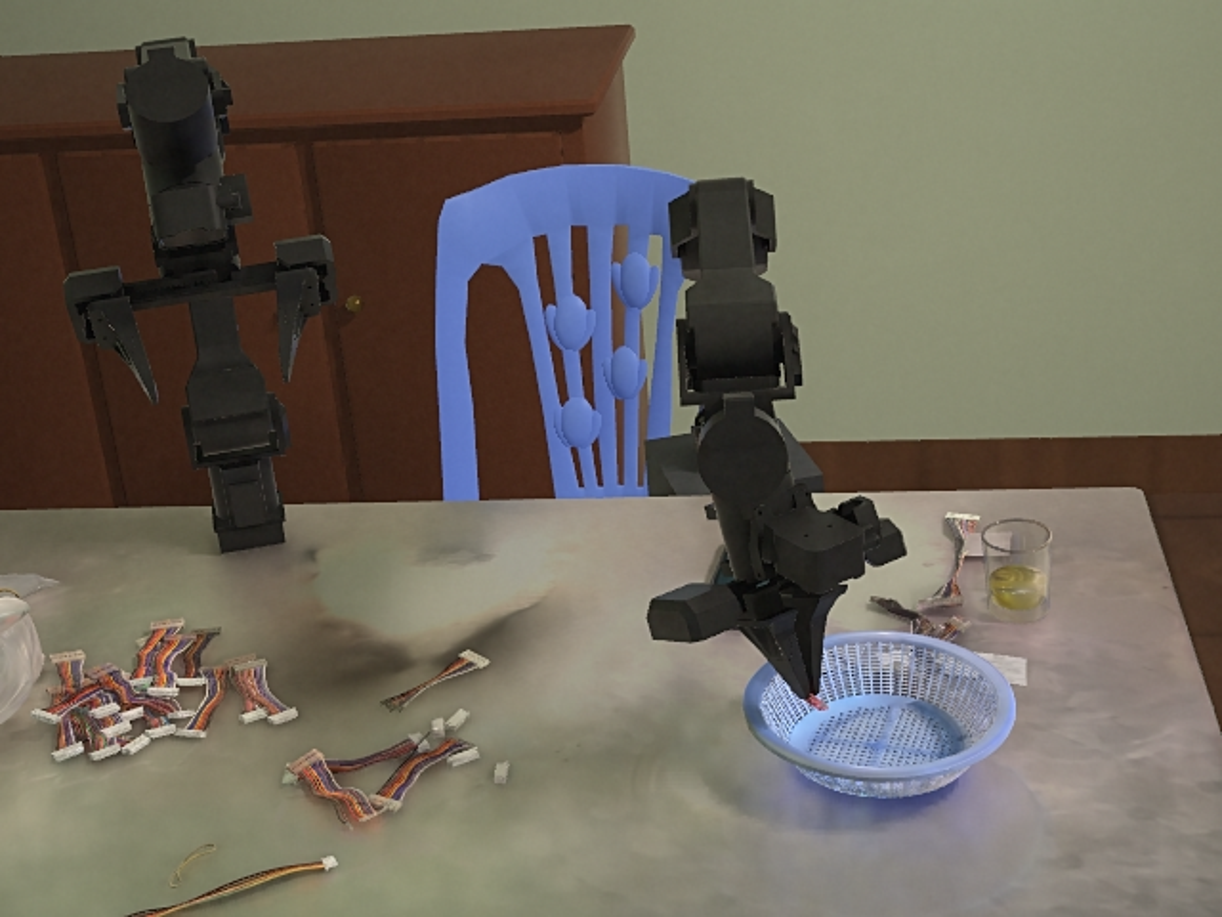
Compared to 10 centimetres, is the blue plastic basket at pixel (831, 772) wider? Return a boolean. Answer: True
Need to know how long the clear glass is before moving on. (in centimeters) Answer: 8 centimetres.
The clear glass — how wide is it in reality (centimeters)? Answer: 5 centimetres.
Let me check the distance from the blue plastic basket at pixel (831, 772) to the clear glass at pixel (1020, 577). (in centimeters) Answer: 30 centimetres.
